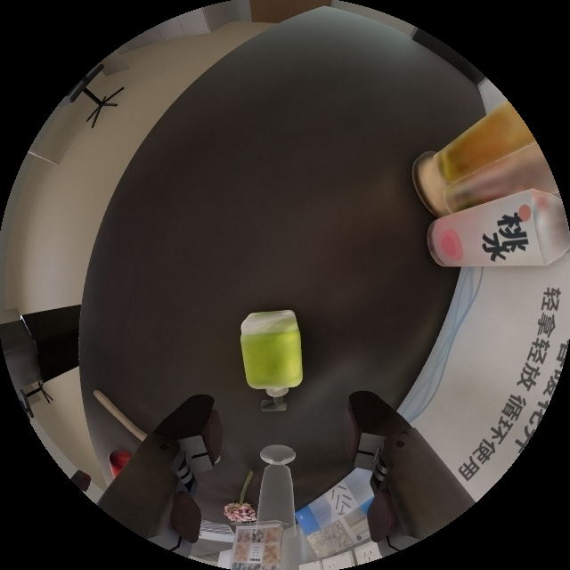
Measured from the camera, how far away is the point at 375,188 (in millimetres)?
208

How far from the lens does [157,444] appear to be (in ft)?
0.205

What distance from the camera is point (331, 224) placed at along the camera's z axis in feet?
0.691

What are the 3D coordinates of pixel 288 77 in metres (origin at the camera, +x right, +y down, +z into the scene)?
(0.005, -0.333, 0.195)

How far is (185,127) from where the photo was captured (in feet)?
0.657

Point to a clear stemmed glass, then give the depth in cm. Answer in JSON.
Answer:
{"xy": [272, 492], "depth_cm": 14.2}

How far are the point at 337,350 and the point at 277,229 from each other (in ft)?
0.504

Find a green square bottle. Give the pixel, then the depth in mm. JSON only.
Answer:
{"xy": [270, 343], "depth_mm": 164}

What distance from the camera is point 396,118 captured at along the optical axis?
0.200 metres

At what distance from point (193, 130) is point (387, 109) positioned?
298 mm

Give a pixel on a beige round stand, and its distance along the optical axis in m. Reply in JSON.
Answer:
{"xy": [421, 178], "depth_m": 0.188}

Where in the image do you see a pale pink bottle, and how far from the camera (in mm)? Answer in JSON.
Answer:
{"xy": [495, 232], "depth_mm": 98}

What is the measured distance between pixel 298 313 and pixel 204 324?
0.110 m

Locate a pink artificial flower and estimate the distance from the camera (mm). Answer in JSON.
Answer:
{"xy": [243, 507], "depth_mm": 214}

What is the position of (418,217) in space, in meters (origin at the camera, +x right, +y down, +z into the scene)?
(0.174, -0.088, 0.210)

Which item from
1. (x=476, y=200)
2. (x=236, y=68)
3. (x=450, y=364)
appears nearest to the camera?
(x=476, y=200)

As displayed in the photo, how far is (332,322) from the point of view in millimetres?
217

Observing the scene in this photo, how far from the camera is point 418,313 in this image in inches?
8.55

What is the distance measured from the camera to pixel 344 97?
0.199m

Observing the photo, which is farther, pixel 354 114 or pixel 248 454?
pixel 248 454

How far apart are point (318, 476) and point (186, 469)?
12.52 inches
